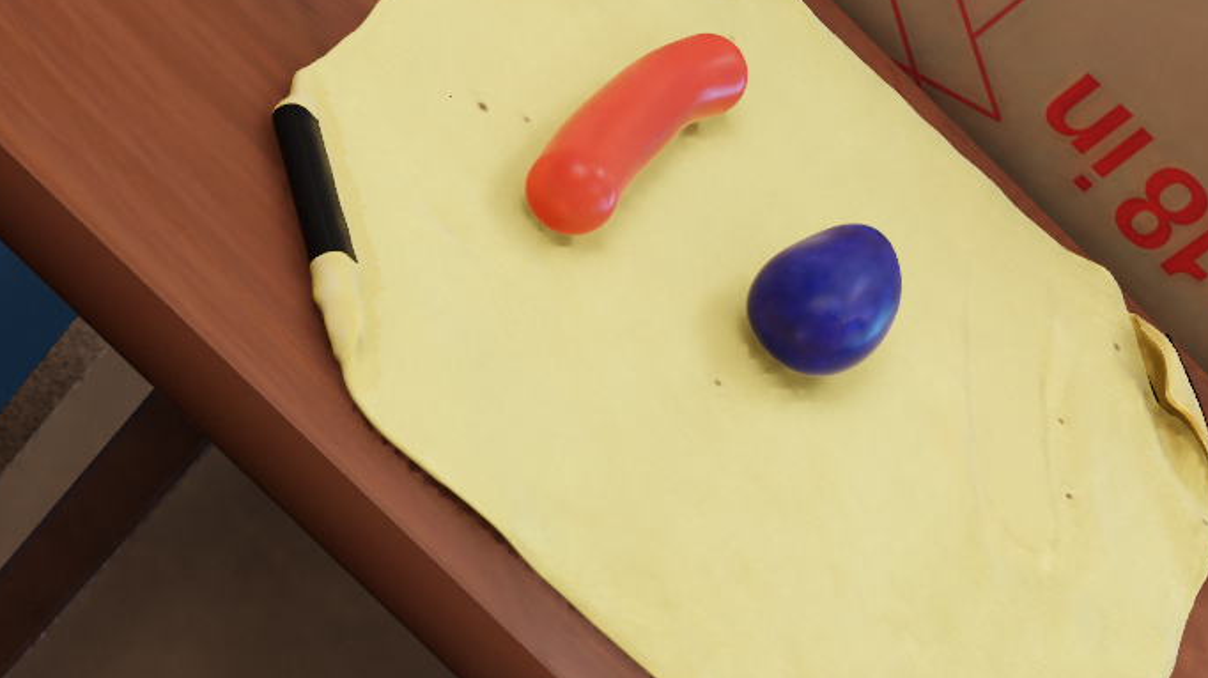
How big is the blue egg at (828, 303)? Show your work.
Physical size ≈ 3.9 cm
Edges: (798, 241), (859, 364)
Size in the image = sqrt((859 - 798)^2 + (364 - 241)^2) = 137 px
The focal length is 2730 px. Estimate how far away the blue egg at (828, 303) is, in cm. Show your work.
Distance from the camera = focal length * physical size / size in the image = 2730 * 3.9 / 137 = 77.7 cm
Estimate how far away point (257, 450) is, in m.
0.639
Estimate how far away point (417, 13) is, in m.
0.761
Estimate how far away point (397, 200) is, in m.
0.707
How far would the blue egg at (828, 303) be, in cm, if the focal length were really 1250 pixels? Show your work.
Distance from the camera = focal length * physical size / size in the image = 1250 * 3.9 / 137 = 35.6 cm
